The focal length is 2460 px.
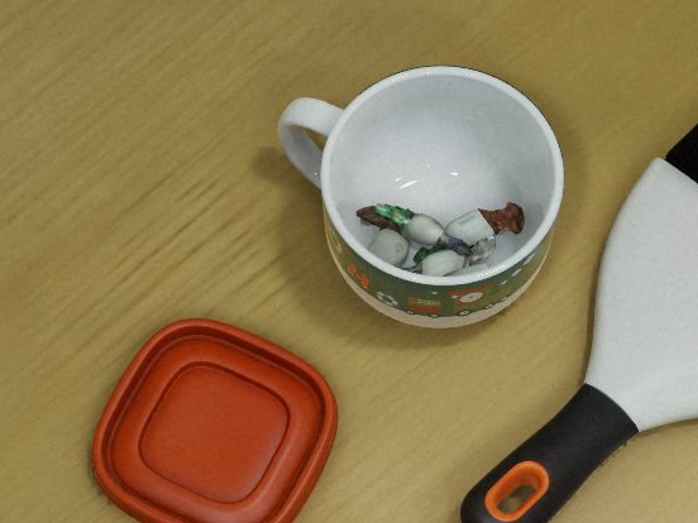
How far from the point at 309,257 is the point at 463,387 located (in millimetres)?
108

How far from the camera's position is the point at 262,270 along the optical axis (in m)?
1.293

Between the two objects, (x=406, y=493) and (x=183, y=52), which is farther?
(x=183, y=52)

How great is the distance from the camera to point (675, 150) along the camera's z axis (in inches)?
50.49

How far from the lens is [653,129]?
132.5cm

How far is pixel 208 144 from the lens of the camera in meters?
1.322

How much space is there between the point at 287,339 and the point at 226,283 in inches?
1.77

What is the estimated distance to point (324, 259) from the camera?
129.5cm

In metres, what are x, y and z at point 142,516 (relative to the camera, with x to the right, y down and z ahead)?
(-0.103, 0.127, 1.228)

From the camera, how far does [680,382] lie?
123.8 cm

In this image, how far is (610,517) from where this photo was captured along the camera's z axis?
123.8cm

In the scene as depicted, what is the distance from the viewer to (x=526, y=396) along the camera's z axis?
1264 millimetres

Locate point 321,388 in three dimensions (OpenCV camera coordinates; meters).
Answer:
(-0.014, 0.065, 1.252)

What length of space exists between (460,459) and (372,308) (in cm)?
9.4

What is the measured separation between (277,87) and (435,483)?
240 millimetres

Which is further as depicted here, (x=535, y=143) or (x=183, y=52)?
(x=183, y=52)
